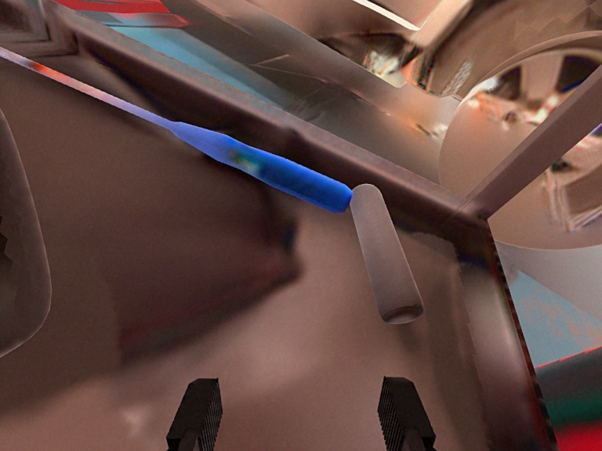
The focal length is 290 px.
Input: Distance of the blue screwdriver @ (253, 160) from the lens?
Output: about 27.1 centimetres
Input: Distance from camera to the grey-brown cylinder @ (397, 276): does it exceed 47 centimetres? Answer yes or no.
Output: no
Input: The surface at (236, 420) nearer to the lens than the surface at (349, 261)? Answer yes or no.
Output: yes
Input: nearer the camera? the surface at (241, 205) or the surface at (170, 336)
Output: the surface at (170, 336)
